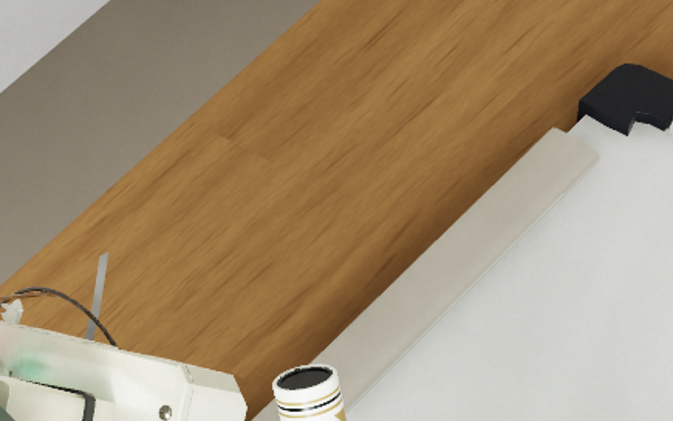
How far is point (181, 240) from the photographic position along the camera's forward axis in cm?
132.0

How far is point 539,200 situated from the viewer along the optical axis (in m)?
1.327

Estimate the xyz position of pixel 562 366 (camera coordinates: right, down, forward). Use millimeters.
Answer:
(70, 48, 1278)

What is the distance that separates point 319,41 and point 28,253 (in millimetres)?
996

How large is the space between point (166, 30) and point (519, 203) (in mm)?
1207

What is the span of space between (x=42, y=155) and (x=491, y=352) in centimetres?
117.3

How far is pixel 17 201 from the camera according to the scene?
2.401 metres

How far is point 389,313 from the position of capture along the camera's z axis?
128.5 centimetres

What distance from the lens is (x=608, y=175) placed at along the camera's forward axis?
1.341 metres

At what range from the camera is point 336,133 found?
1360 mm

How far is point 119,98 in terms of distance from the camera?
2.470 metres

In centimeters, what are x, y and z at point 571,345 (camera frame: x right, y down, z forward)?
(7.3, 4.2, 128.4)

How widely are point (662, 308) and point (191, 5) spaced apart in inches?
49.59

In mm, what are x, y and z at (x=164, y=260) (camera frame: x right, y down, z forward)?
(-54, 16, 1313)

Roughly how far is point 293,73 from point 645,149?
0.399 ft

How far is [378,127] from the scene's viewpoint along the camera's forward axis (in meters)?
1.363

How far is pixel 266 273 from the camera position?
4.302 ft

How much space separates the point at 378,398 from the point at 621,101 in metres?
0.156
